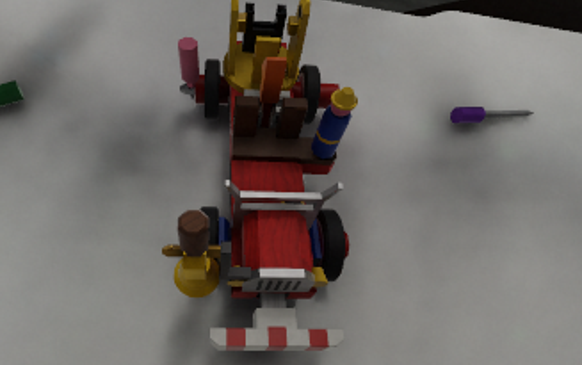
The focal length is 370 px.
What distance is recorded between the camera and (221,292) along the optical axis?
0.240 metres

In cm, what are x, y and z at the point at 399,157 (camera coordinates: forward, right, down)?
(33.7, 9.0, -2.0)

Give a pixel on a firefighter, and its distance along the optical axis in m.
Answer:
(340,104), 0.219 m

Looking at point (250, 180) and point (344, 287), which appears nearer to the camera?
point (250, 180)

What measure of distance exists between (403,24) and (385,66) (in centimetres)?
7.9

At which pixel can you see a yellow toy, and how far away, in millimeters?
(200, 282), 170 millimeters

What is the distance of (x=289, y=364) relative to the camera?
0.738 feet

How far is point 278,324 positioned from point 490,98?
12.78 inches

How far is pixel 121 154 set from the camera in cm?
28.4

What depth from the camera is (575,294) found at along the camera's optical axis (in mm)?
296

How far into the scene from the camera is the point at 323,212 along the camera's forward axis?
23.9cm

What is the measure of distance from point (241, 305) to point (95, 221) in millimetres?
123

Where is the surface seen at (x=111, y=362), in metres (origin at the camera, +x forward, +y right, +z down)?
(0.201, -0.110, 0.110)

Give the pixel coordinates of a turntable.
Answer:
[250,52]

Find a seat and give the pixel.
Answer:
(246,137)

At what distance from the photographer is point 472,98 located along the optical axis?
0.396m

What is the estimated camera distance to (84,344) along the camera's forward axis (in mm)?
203

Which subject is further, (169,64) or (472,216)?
(169,64)

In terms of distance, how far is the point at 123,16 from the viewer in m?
0.375

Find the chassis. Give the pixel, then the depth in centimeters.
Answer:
(262, 234), 19.5 centimeters

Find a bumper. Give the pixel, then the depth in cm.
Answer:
[269, 333], 19.0 cm

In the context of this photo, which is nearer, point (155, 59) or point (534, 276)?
point (534, 276)

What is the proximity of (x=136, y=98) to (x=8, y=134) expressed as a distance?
0.110 m
